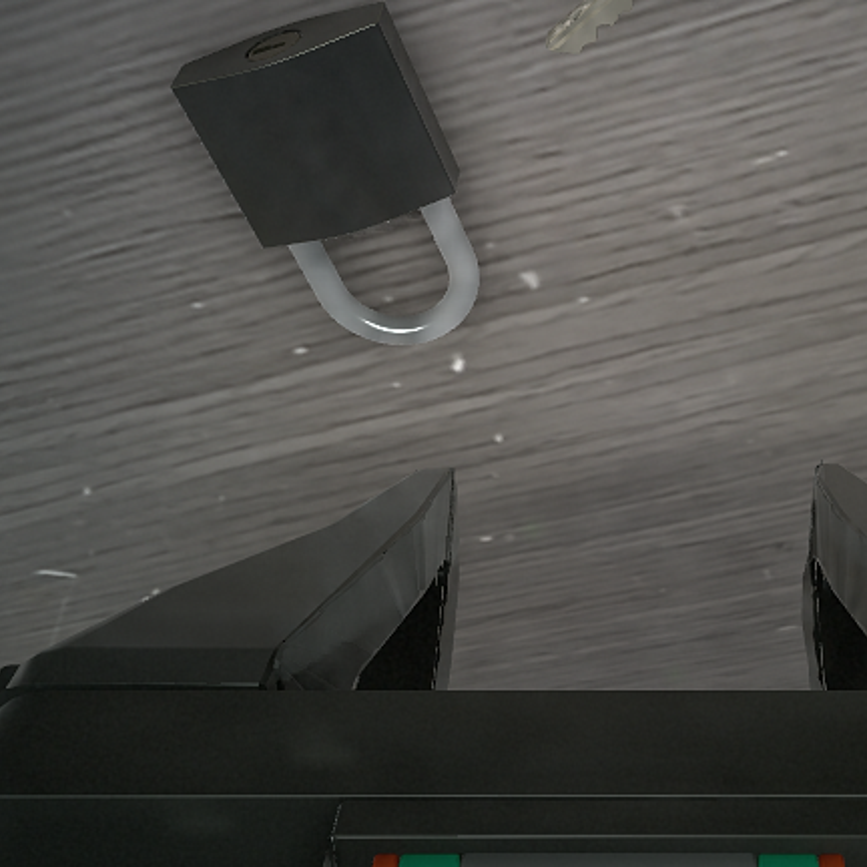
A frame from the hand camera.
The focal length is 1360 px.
1. Lateral offset, tool tip to the black padlock located at x=302, y=91?
A: right 4.5 cm
B: left 4.5 cm
B
2. Lateral offset, tool tip to the spot at pixel x=863, y=219?
A: left 3.7 cm
B: right 3.7 cm
B
3. Up or down in the image to point at the black padlock located at x=302, y=91?
A: down
B: up
B
